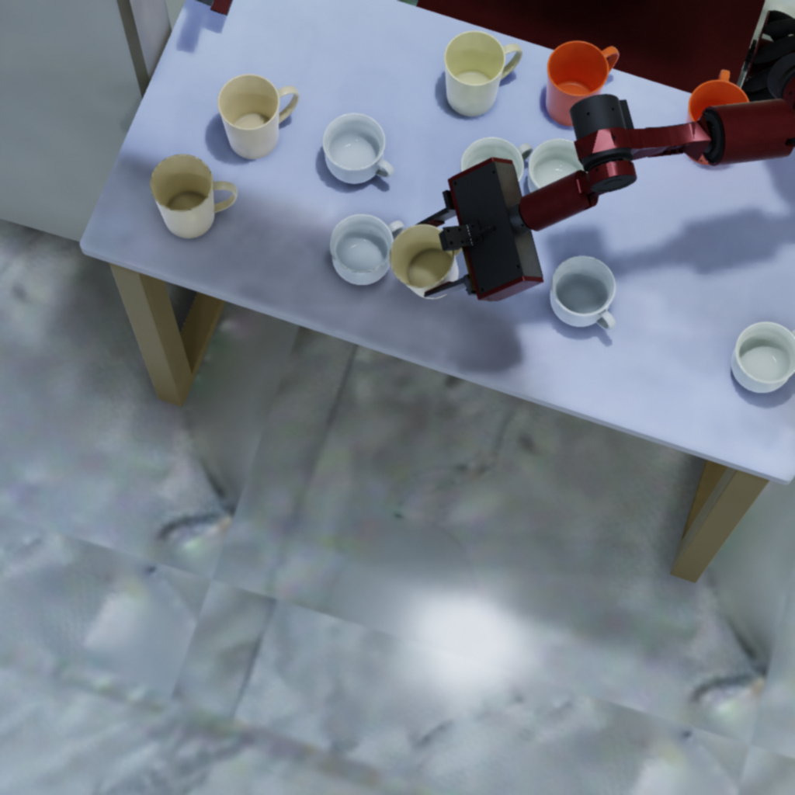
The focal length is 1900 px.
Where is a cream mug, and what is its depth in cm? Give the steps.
Pixel: (252, 101)
Endpoints: (218, 96), (278, 126)
Size in the image = sqrt((278 - 218)^2 + (126 - 96)^2) = 67 px
Physical size ≈ 9.2 cm
Depth = focal length * physical size / size in the image = 1900 * 9.2 / 67 = 260.9 cm
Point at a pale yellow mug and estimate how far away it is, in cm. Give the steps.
Pixel: (475, 62)
Endpoints: (444, 52), (499, 85)
Size in the image = sqrt((499 - 444)^2 + (85 - 52)^2) = 64 px
Physical size ≈ 8.6 cm
Depth = focal length * physical size / size in the image = 1900 * 8.6 / 64 = 255.3 cm
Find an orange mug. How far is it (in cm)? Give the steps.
Pixel: (581, 78)
Endpoints: (547, 66), (601, 92)
Size in the image = sqrt((601 - 547)^2 + (92 - 66)^2) = 60 px
Physical size ≈ 8.0 cm
Depth = focal length * physical size / size in the image = 1900 * 8.0 / 60 = 253.3 cm
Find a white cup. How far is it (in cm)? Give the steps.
Pixel: (592, 282)
Endpoints: (583, 255), (583, 326)
Size in the image = 326 - 255 = 71 px
Physical size ≈ 9.4 cm
Depth = focal length * physical size / size in the image = 1900 * 9.4 / 71 = 251.5 cm
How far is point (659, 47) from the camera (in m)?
3.110
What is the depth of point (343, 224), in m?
2.498
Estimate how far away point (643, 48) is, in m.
3.109
